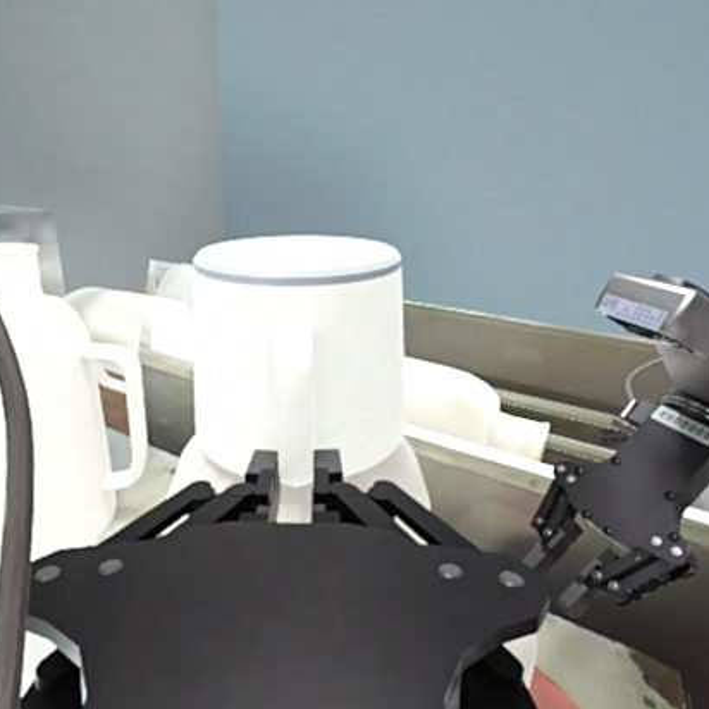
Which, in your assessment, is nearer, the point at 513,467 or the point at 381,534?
the point at 381,534

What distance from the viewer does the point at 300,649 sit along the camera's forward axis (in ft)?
0.224

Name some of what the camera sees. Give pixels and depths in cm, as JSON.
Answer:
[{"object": "white cylinder", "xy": [291, 312], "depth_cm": 14.9}]

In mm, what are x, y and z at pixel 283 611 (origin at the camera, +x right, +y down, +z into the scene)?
(-12, 40, 75)

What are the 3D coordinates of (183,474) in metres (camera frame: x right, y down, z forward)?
(-0.074, 0.050, 0.195)

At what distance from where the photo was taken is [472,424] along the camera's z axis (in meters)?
0.462

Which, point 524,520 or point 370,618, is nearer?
point 370,618

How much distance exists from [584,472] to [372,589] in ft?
1.017

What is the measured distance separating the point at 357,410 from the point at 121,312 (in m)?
0.609

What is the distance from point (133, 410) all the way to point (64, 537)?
131 mm

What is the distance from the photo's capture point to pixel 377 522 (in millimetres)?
107

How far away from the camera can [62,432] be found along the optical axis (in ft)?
1.290

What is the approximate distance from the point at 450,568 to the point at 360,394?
0.084m

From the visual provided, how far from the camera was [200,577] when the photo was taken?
8.1 centimetres

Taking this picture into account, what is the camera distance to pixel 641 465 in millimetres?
330

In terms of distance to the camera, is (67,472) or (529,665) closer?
(529,665)

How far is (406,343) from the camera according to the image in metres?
0.940

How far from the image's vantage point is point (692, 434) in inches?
12.73
